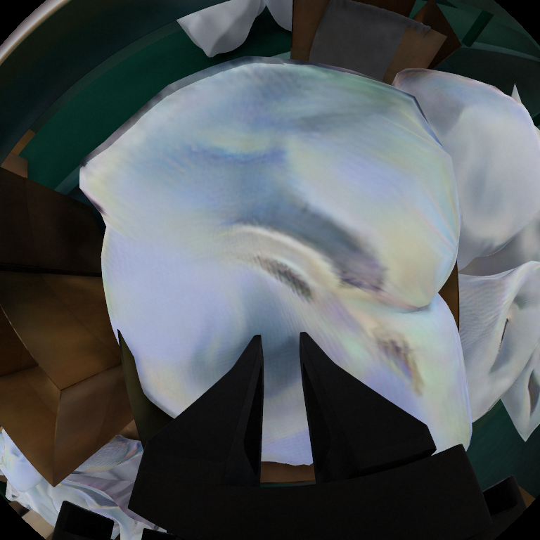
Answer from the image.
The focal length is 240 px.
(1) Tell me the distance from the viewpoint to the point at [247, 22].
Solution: 33cm
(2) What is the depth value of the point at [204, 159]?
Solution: 7cm
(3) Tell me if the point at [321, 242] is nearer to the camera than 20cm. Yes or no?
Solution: yes
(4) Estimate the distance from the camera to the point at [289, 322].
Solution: 12cm
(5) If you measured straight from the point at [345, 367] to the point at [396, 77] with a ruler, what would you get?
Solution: 24cm
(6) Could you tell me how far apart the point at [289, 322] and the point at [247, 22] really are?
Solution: 61cm
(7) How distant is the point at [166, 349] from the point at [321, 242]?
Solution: 9cm
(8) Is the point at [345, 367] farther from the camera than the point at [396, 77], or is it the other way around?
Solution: the point at [396, 77]
